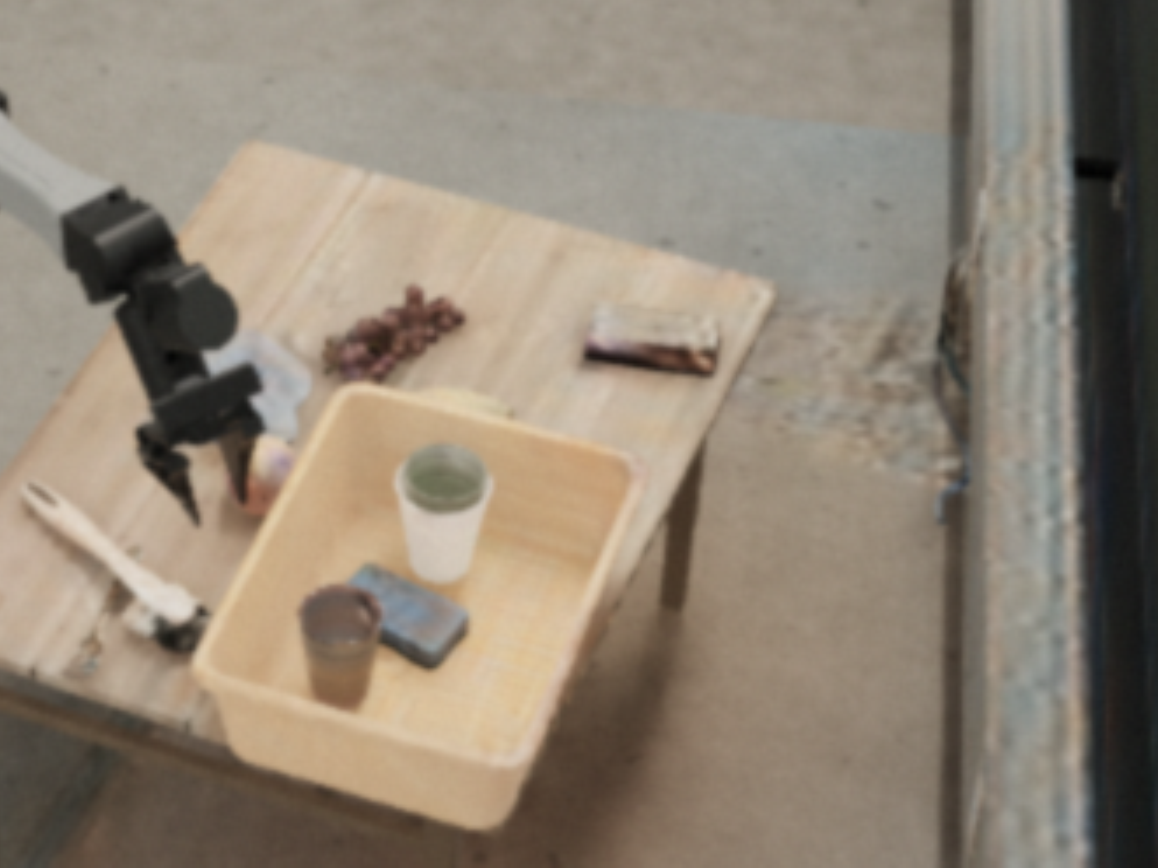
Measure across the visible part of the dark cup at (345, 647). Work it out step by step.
Real size ≈ 6.2 cm
Edges: (305, 647), (376, 647)
Apparent size = 376 − 305 = 71 px
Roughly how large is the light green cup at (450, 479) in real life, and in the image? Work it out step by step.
Real size ≈ 7.6 cm
Edges: (403, 479), (486, 479)
Apparent size = 486 − 403 = 83 px
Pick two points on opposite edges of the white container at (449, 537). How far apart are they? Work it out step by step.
Real size ≈ 7.0 cm
Edges: (402, 520), (478, 532)
Apparent size = √((478 − 402)² + (532 − 520)²) = 77 px
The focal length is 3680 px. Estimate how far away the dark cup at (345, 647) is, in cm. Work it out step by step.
Depth = focal length × real size ÷ apparent size = 3680 × 6.2 ÷ 71 = 321.4 cm
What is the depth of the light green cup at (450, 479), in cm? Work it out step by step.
Depth = focal length × real size ÷ apparent size = 3680 × 7.6 ÷ 83 = 337.0 cm
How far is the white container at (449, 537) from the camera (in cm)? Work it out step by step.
Depth = focal length × real size ÷ apparent size = 3680 × 7.0 ÷ 77 = 334.5 cm
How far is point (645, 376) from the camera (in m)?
3.604
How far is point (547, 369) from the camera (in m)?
3.609
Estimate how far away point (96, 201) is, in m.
3.099
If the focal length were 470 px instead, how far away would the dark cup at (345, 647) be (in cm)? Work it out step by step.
Depth = focal length × real size ÷ apparent size = 470 × 6.2 ÷ 71 = 41.0 cm
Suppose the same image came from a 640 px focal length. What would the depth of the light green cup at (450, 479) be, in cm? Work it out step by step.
Depth = focal length × real size ÷ apparent size = 640 × 7.6 ÷ 83 = 58.6 cm
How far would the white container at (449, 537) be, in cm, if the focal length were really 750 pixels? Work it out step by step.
Depth = focal length × real size ÷ apparent size = 750 × 7.0 ÷ 77 = 68.2 cm
